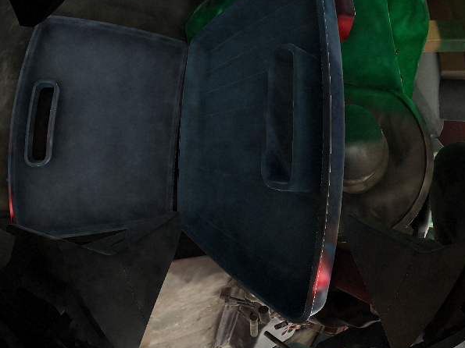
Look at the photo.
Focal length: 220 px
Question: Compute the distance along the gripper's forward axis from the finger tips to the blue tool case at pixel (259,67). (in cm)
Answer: 13.8 centimetres.

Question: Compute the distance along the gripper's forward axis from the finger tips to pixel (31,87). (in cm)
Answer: 10.0 centimetres.

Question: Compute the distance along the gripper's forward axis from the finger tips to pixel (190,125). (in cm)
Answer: 22.5 centimetres.

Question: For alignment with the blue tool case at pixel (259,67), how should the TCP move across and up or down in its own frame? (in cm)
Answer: It's 0.3 centimetres to the right and 10.0 centimetres up in the gripper's frame.

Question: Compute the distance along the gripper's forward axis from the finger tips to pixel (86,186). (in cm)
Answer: 14.1 centimetres.

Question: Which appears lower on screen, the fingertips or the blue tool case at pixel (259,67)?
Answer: In the image, the fingertips appear lower than the blue tool case at pixel (259,67).

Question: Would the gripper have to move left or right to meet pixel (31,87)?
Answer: Confirmed: left.

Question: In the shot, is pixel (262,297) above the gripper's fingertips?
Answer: No.

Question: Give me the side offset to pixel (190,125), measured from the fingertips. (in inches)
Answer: It's 3.8 inches to the left.

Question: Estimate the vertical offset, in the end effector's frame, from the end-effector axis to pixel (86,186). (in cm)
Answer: For the arm to point straight at pixel (86,186), its up/down shift in the gripper's frame is 3.6 centimetres down.

